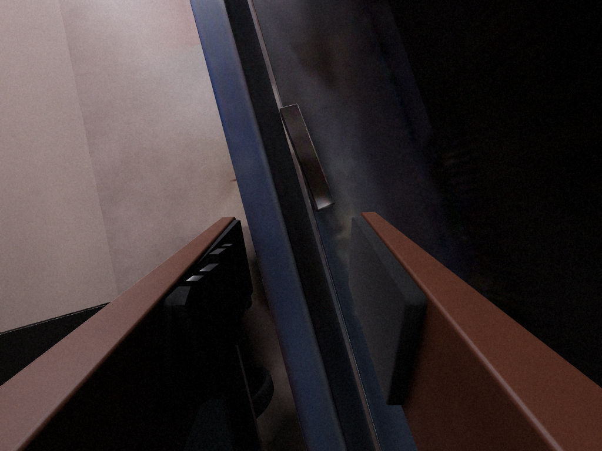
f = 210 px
Q1. Estimate how far the spot at (61, 56) lies from the spot at (34, 224) in the physical scene. Give it in centimeters.
A1. I'd say 66.1 cm.

Q2. Say the depth of the spot at (48, 244). Give it in centimeters.
A2. The camera is 74.9 cm from the spot at (48, 244).

Q3. Distance of the spot at (61, 56) from the lens (centimeters)?
A3. Depth: 80.3 cm.

Q4. between the spot at (460, 339) and the spot at (34, 224) which is further from camera
A4. The spot at (34, 224) is further away.

Q5. Say the depth of the spot at (205, 419). Give it in centimeters.
A5. 31.8 cm.

Q6. For this image, determine the depth of the spot at (233, 391). Give it in centimeters.
A6. Its depth is about 40.6 cm.

Q7. Estimate how far from the lens the spot at (44, 23) is. Give it in centimeters.
A7. Around 81.6 cm.

